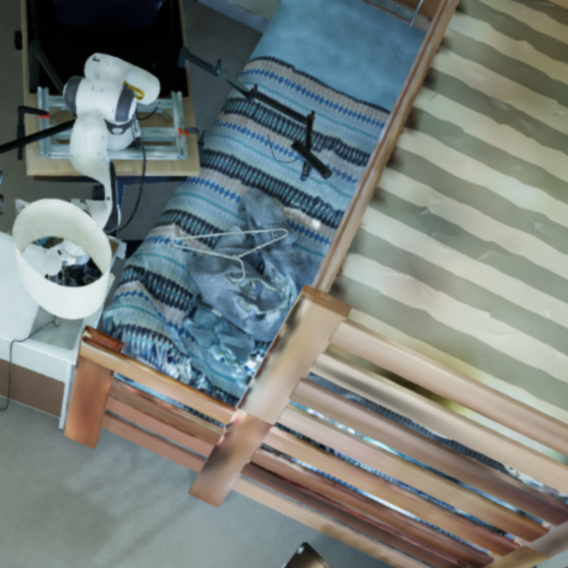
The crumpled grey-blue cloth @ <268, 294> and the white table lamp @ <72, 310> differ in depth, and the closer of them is the white table lamp.
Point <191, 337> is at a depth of 3.84 m.
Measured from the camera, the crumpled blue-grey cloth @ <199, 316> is 3.85 m away.
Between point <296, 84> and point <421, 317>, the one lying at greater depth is point <296, 84>.
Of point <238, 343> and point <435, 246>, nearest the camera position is point <435, 246>.
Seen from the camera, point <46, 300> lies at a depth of 3.23 m.
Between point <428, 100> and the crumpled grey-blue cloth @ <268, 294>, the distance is 0.94 m.
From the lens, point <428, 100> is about 3.38 m away.
